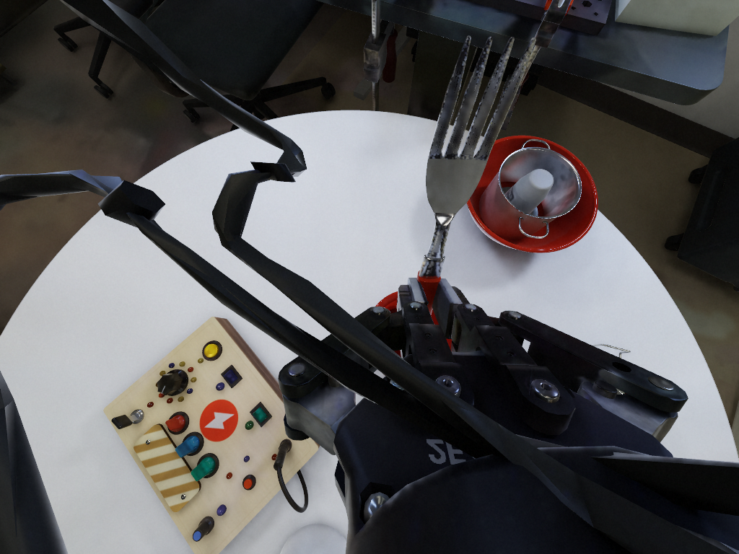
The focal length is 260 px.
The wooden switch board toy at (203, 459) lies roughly 11.5 inches from the fingertips.
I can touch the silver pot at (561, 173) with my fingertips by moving 7.7 inches to the right, 2.7 inches up and 7.7 inches forward.
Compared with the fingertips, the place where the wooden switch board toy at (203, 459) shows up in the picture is lower.
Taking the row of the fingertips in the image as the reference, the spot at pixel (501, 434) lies below it.
